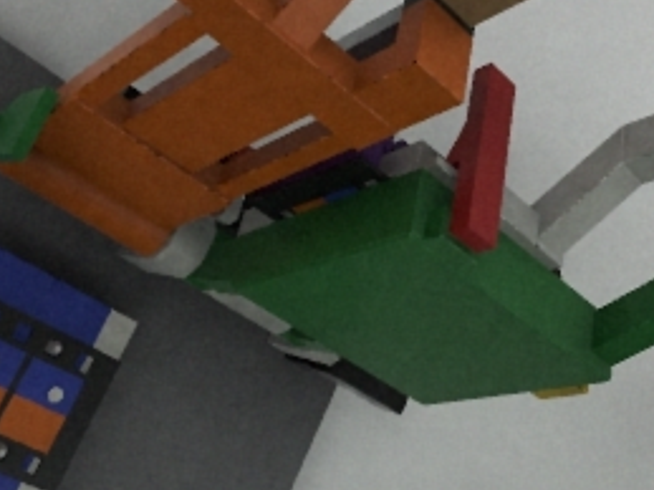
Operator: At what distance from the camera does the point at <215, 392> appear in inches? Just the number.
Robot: 13.9
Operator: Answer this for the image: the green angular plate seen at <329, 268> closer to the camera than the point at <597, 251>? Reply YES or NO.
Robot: YES
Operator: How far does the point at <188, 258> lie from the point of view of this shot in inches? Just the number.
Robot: 11.9
